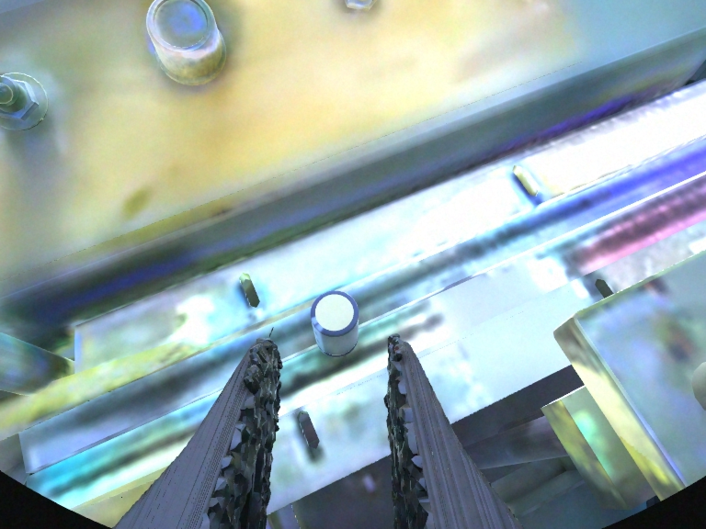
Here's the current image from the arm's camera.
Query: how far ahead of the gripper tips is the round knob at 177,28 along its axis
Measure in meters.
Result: 0.080 meters forward.
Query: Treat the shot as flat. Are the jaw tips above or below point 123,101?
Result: In the shot, the jaw tips are below point 123,101.
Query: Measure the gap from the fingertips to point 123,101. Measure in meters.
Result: The fingertips are 0.106 meters from point 123,101.
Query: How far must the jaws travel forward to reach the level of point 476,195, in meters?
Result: It's 0.073 meters.
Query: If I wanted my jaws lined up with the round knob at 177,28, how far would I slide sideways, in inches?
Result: About 1.8 inches left.
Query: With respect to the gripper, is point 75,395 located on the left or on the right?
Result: Left for point 75,395.
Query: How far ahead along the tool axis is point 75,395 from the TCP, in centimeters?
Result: About 0.8 centimeters.
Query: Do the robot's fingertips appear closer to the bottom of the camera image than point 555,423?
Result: No.
